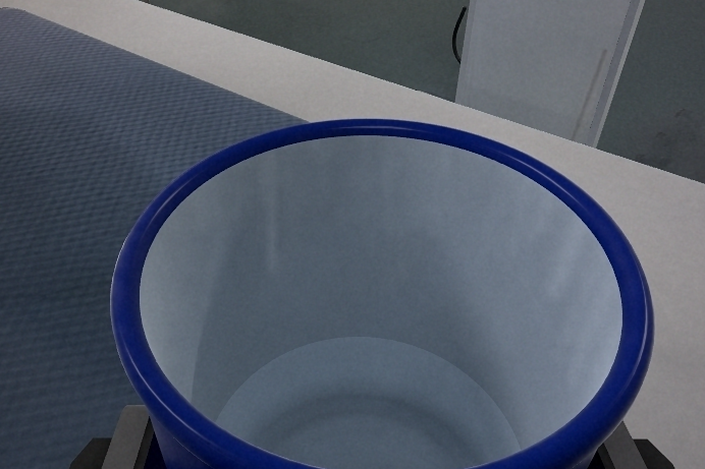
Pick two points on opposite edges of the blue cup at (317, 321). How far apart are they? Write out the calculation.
Physical size ≈ 6.7 cm
Endpoints: (111, 321), (655, 321)
Apparent size = 655 - 111 = 544 px
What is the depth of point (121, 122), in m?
0.355
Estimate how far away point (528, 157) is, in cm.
10.3
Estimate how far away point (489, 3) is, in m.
1.266
